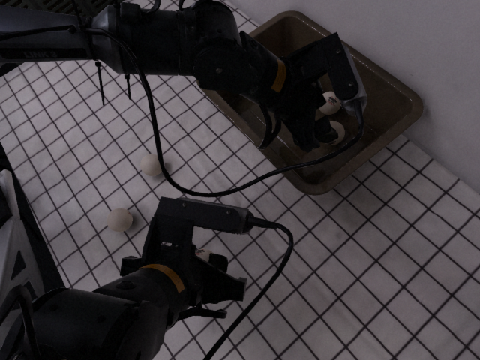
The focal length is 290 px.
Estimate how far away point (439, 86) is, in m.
0.38
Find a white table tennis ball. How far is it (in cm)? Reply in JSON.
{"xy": [120, 224], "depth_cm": 46.4}
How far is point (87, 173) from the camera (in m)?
0.55
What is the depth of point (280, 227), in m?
0.27
